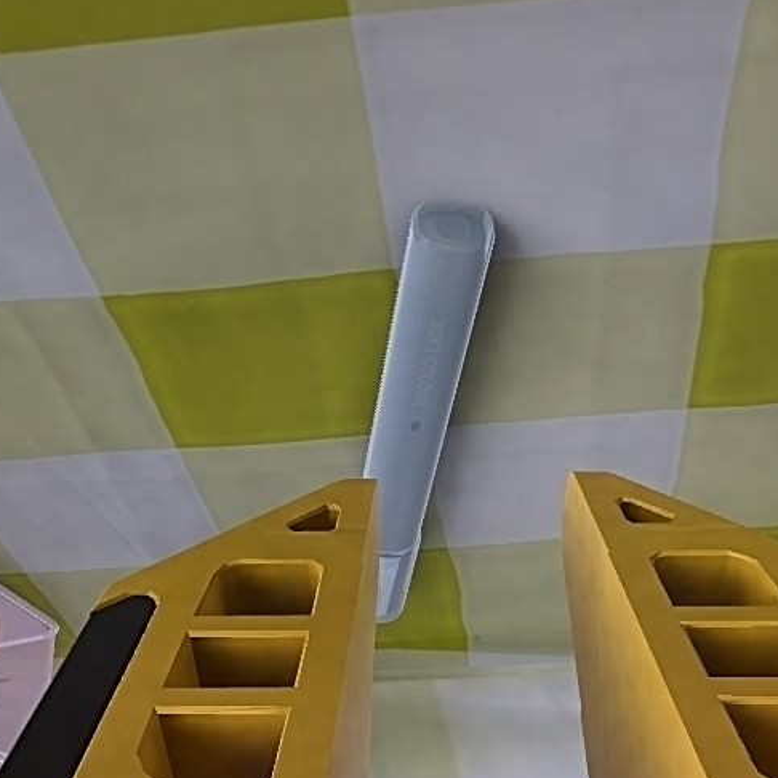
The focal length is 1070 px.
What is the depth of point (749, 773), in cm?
8.0
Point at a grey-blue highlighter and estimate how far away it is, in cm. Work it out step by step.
Pixel: (421, 415)
Edges: (382, 370), (457, 385)
Apparent size = sqrt((457 - 382)^2 + (385 - 370)^2) = 76 px
Real size: about 1.5 cm
Depth = focal length * real size / apparent size = 1070 * 1.5 / 76 = 21.1 cm
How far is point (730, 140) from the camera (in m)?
0.176
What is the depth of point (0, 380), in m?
0.220
